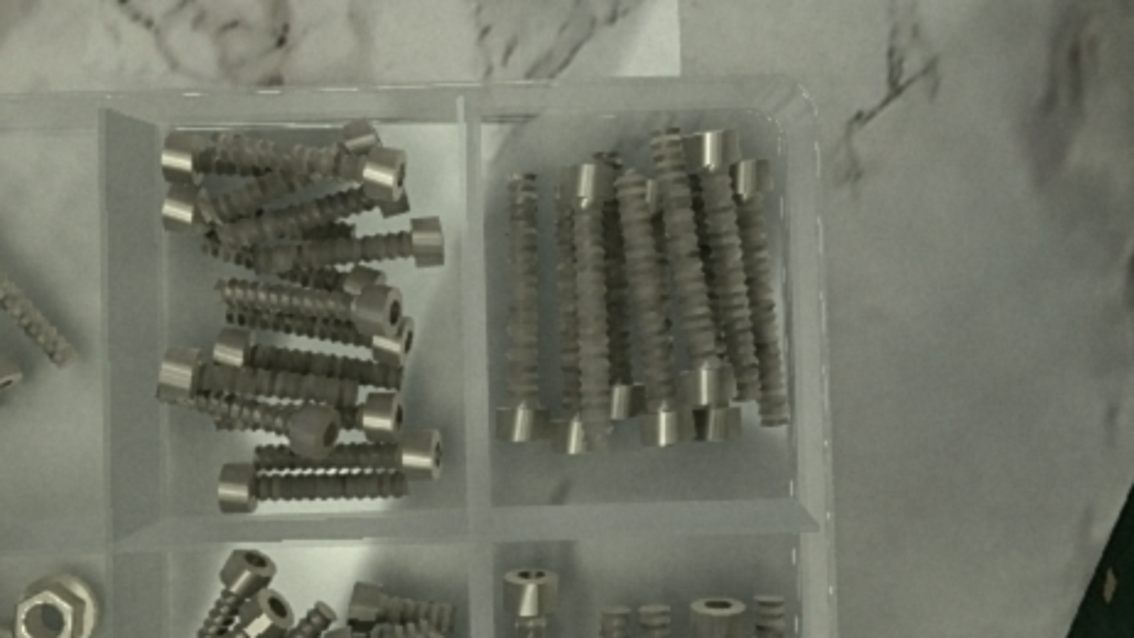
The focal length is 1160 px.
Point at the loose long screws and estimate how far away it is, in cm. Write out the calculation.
Pixel: (700, 258)
Opposite edges: (508, 299), (773, 280)
Apparent size = √((773 − 508)² + (299 − 280)²) = 266 px
Physical size ≈ 4.0 cm
Depth = focal length × physical size / apparent size = 1160 × 4.0 / 266 = 17.4 cm
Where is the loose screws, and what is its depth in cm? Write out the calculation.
Pixel: (268, 371)
Opposite edges: (297, 500), (301, 145)
Apparent size = √((301 − 297)² + (500 − 145)²) = 355 px
Physical size ≈ 5.2 cm
Depth = focal length × physical size / apparent size = 1160 × 5.2 / 355 = 17.0 cm
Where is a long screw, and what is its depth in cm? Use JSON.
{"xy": [531, 592], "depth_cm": 16.8}
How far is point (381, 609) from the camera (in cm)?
17.1
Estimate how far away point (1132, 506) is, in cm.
19.9
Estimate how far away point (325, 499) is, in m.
0.173
